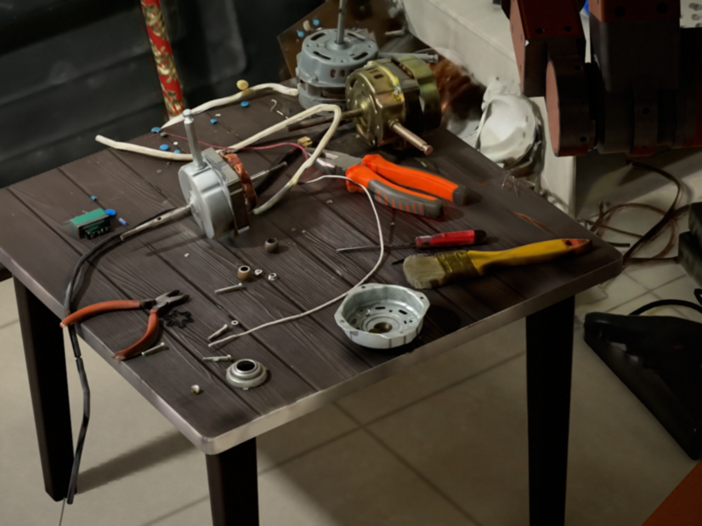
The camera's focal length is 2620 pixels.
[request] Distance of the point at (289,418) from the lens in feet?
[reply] 8.7
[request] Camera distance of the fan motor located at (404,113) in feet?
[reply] 9.8
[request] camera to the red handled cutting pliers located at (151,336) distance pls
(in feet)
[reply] 9.0
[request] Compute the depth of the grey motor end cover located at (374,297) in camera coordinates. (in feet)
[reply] 9.1
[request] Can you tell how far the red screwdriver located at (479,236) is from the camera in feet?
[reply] 9.4
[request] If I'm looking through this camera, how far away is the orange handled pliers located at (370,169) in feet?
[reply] 9.8
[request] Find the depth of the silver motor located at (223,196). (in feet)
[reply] 9.4
